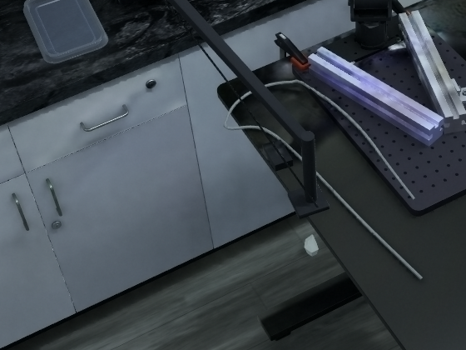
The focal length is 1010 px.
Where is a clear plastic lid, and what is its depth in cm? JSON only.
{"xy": [60, 24], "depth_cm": 226.4}
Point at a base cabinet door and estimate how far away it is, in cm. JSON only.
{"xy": [96, 222], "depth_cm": 244.9}
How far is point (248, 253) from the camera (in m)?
2.853
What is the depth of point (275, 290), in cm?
275.6
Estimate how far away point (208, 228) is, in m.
2.663
